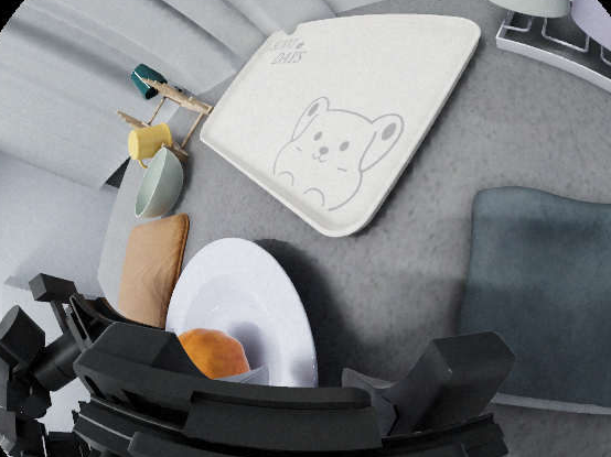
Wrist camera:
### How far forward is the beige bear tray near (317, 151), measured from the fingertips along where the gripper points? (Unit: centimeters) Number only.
14.2

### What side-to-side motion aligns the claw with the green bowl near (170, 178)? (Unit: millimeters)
left 231

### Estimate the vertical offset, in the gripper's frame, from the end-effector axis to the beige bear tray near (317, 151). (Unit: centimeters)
up 12.3

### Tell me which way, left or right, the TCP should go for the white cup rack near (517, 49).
right

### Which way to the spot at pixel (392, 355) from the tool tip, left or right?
right

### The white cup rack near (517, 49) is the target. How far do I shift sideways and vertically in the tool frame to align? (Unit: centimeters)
right 18.5, up 23.9

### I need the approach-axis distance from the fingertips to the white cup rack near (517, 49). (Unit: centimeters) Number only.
7.6

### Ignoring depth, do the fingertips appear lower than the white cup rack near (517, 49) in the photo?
Yes

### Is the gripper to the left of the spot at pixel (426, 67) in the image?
Yes

